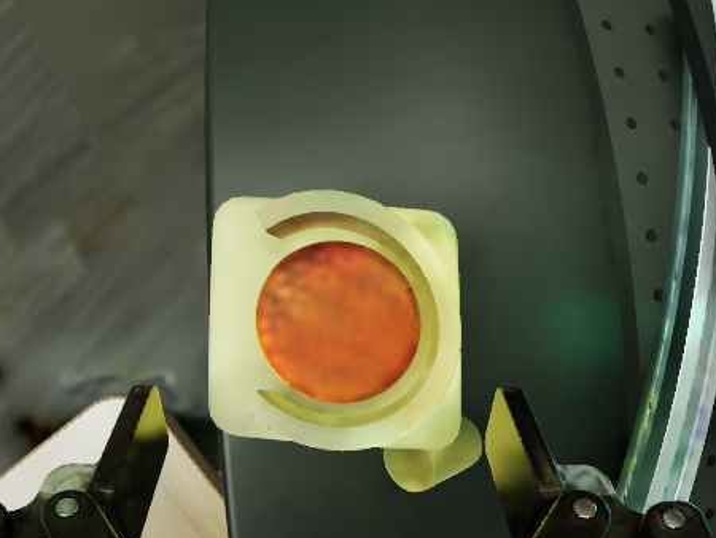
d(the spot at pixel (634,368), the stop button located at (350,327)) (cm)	15
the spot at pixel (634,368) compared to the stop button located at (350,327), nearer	stop button located at (350,327)
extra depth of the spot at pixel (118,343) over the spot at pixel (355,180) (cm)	87
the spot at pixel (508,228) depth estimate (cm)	23
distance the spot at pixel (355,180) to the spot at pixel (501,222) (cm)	6
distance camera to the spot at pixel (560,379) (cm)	22
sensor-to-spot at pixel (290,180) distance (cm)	23
